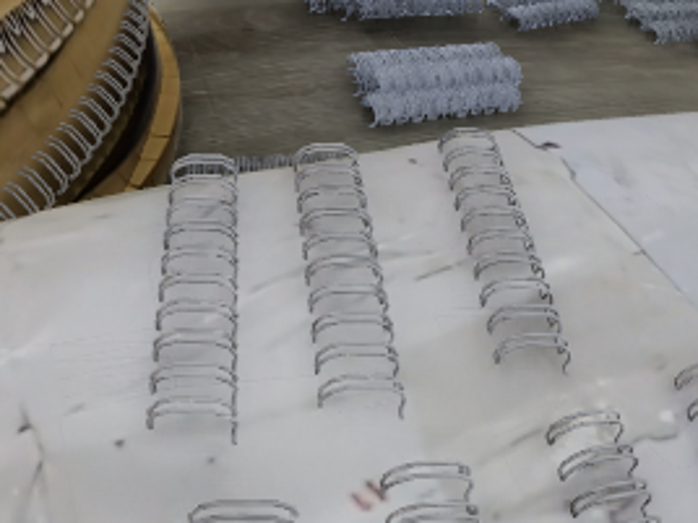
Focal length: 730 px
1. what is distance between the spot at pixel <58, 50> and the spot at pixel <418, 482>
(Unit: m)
0.184 meters
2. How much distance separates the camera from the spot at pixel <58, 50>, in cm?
22.8 centimeters
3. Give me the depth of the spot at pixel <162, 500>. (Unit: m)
0.128 meters
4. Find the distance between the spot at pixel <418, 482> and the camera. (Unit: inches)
5.4 inches
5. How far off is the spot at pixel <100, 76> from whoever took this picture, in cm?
26.3 centimeters
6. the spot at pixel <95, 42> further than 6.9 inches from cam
Yes
